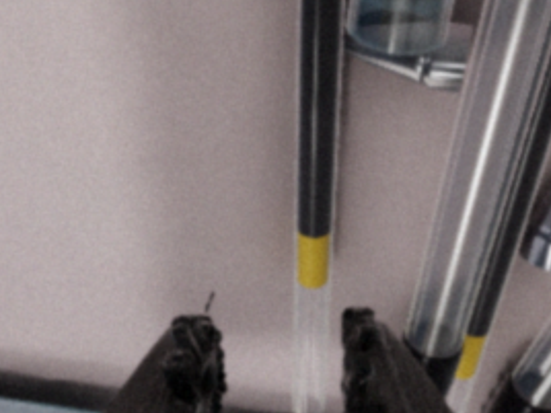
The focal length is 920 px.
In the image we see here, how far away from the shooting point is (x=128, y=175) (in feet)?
0.43

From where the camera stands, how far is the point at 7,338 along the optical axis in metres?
0.15

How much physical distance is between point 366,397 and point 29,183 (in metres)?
0.07

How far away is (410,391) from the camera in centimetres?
7.8

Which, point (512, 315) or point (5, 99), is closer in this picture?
point (5, 99)

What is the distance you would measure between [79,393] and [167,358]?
3.45 inches

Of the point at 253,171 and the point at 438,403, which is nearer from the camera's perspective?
the point at 438,403

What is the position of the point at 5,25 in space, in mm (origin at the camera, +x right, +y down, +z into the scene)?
(-34, -23, 115)

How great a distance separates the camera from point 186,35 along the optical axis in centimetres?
11.6

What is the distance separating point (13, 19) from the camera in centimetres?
11.5

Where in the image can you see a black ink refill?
[311, 381]

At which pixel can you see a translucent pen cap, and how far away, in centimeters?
(393, 19), 10.1 centimeters

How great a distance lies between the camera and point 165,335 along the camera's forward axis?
0.298 feet

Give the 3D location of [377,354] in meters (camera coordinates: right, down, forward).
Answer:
(0.010, 0.014, 0.086)

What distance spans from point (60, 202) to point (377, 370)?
0.220 feet

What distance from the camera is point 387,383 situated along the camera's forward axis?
0.262ft

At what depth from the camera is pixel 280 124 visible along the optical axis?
0.410 ft

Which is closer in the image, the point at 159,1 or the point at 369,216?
the point at 159,1
